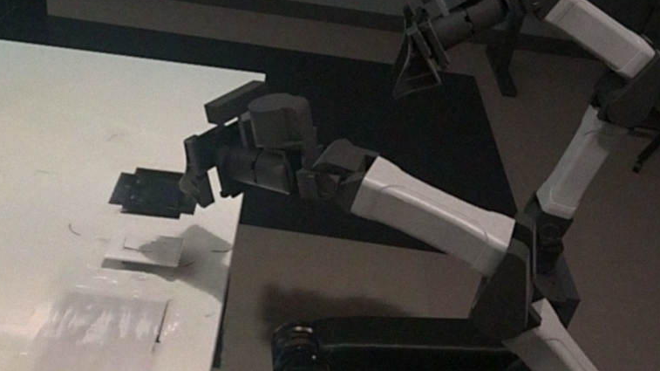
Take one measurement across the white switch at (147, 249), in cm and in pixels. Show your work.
Actual size ≈ 11.0 cm
Edges: (109, 245), (180, 254)
Size in pixels = √((180 − 109)² + (254 − 245)²) = 72 px
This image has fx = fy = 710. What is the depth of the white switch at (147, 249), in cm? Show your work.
Distance from the camera = focal length × actual size ÷ size in pixels = 710 × 11.0 ÷ 72 = 108.5 cm
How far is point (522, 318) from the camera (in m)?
0.810
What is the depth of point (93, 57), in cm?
168.8
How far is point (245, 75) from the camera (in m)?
1.700
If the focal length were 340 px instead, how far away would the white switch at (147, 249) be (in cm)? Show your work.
Distance from the camera = focal length × actual size ÷ size in pixels = 340 × 11.0 ÷ 72 = 51.9 cm
